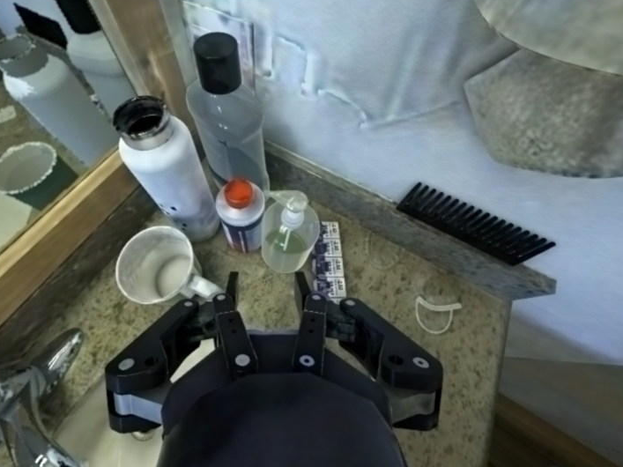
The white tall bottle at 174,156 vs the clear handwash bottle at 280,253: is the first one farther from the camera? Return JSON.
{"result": false}
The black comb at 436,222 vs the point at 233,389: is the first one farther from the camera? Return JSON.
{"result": true}
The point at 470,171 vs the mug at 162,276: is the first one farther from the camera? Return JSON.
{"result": false}
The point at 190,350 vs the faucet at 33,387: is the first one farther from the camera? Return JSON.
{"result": false}
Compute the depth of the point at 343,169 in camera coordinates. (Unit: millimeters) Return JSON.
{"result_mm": 403}
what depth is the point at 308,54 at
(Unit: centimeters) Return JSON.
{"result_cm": 25.9}
